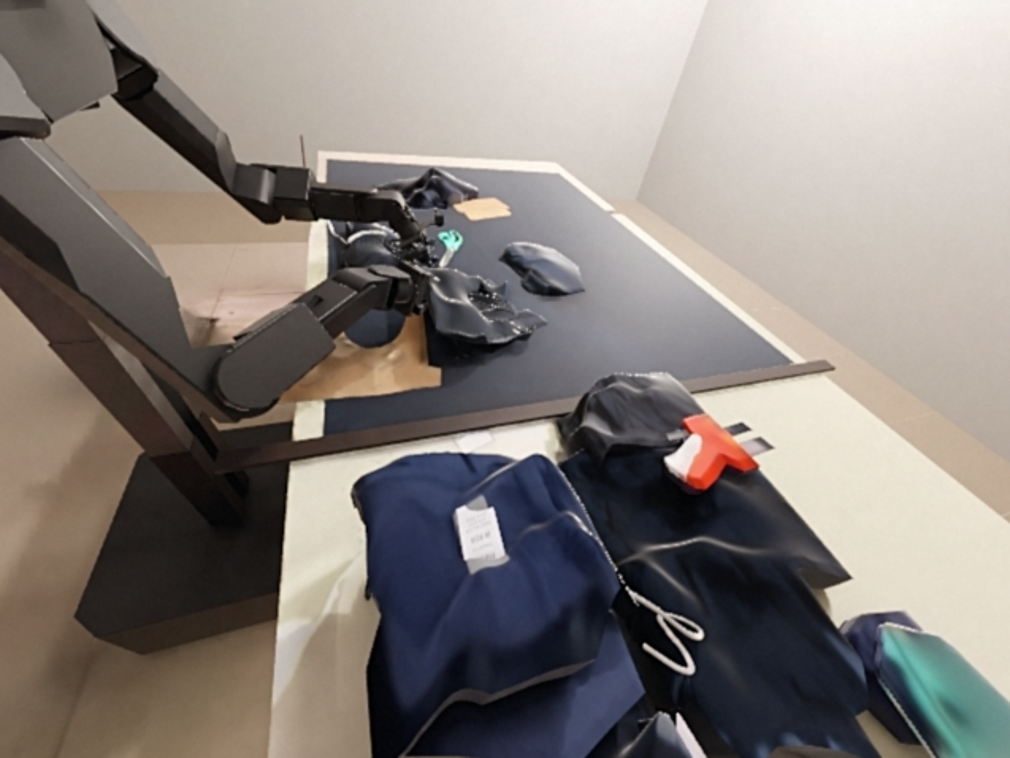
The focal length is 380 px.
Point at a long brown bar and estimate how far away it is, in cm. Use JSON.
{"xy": [401, 436], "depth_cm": 66.7}
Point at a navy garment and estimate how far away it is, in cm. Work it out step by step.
Location: (508, 560)
Opposite edges: (388, 462), (508, 694)
Size in pixels = √((508 − 388)² + (694 − 462)²) = 261 px
Actual size ≈ 24.8 cm
Depth = focal length × actual size ÷ size in pixels = 380 × 24.8 ÷ 261 = 36.1 cm
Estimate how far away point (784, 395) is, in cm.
89.6
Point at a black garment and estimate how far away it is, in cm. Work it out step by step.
Location: (655, 409)
Opposite edges: (559, 432), (694, 398)
Size in pixels = √((694 − 559)² + (432 − 398)²) = 139 px
Actual size ≈ 26.4 cm
Depth = focal length × actual size ÷ size in pixels = 380 × 26.4 ÷ 139 = 72.2 cm
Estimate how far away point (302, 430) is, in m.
0.665
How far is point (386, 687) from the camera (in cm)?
30.6
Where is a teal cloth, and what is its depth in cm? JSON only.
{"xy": [996, 757], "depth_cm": 39.6}
